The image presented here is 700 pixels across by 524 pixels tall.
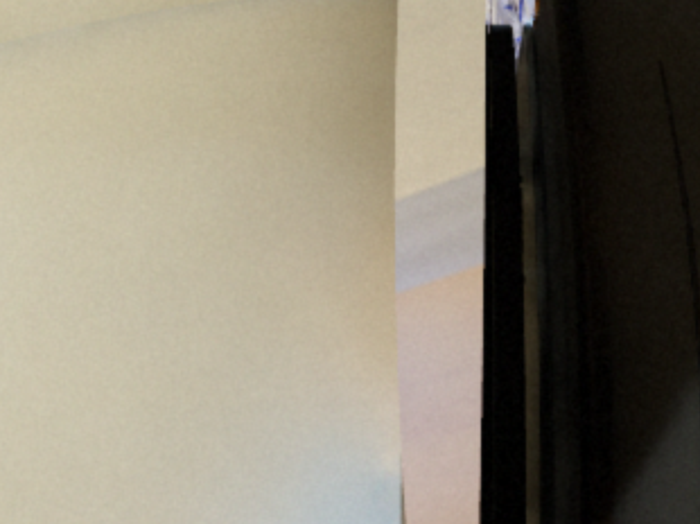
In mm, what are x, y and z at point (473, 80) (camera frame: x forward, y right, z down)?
(79, 19, -29)

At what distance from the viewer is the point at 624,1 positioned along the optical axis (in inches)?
5.74

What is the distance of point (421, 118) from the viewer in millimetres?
82

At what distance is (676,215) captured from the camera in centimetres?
12.5

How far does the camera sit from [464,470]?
9.2 centimetres

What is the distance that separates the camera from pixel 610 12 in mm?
146

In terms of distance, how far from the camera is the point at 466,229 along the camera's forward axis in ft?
0.274

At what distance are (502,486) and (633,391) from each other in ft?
0.152

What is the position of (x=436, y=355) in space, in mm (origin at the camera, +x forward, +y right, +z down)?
(89, 14, 16)

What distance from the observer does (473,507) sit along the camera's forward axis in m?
0.094

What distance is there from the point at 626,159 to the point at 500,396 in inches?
3.04

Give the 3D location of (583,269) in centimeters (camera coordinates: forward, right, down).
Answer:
(13.0, 6.1, 0.3)

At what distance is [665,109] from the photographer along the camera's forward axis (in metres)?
0.133

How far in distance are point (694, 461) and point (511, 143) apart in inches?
4.40

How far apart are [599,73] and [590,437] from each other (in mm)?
107

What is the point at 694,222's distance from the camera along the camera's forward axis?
124mm
